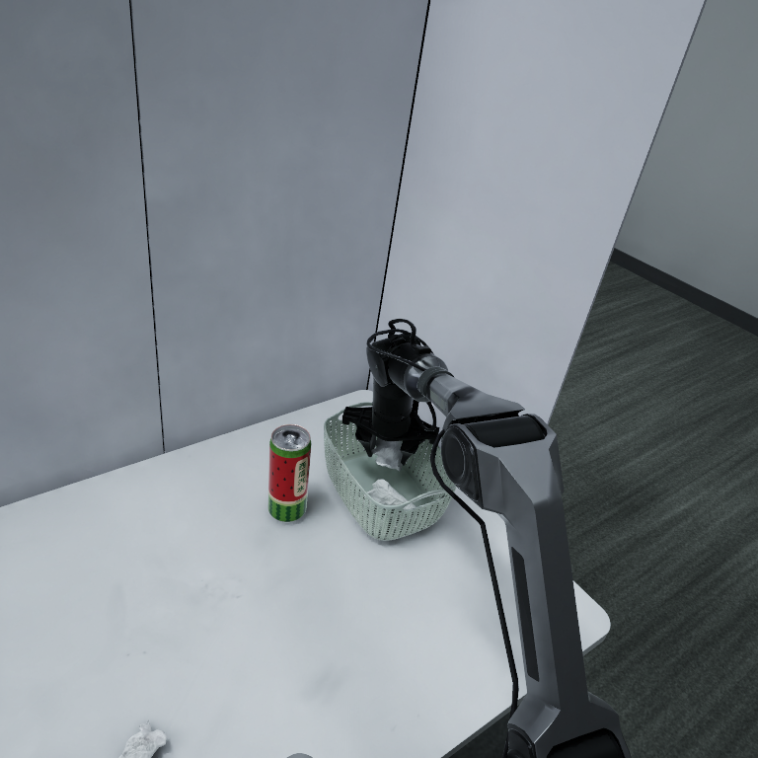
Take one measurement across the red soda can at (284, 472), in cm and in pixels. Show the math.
Real size ≈ 5.6 cm
Opposite edges: (268, 472), (308, 474)
Apparent size = √((308 - 268)² + (474 - 472)²) = 40 px
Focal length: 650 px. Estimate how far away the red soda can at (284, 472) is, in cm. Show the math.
Distance = focal length · real size / apparent size = 650 · 5.6 / 40 = 91.0 cm
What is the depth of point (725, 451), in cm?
244.8
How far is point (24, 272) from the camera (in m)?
0.759
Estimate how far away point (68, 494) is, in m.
0.944
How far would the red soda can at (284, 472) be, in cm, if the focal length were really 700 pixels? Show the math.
Distance = focal length · real size / apparent size = 700 · 5.6 / 40 = 98.0 cm
